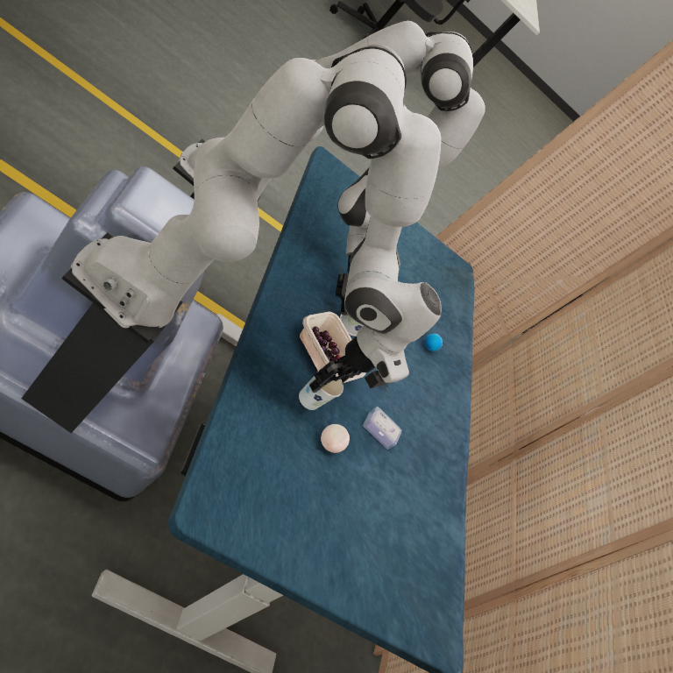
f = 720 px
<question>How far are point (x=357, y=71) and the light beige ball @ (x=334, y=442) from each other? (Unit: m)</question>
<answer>0.80</answer>
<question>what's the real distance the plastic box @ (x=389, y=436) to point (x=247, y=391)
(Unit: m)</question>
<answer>0.38</answer>
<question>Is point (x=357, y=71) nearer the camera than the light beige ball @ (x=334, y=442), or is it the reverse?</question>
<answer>point (x=357, y=71)</answer>
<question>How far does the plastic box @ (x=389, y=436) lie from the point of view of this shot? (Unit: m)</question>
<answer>1.71</answer>
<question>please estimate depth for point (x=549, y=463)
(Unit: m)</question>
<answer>2.19</answer>
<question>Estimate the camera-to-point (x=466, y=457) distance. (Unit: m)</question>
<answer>1.91</answer>
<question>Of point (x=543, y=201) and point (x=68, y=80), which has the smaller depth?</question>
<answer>point (x=543, y=201)</answer>
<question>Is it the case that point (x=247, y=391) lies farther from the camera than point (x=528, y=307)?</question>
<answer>no</answer>
